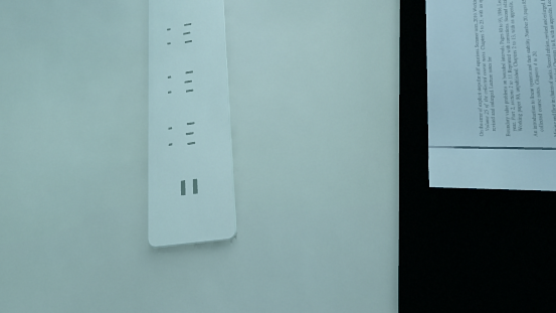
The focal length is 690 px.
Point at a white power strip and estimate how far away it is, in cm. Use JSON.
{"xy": [183, 204], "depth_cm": 48.6}
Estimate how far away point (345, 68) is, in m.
0.501
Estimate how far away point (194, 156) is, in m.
0.500
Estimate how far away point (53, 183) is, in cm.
52.4
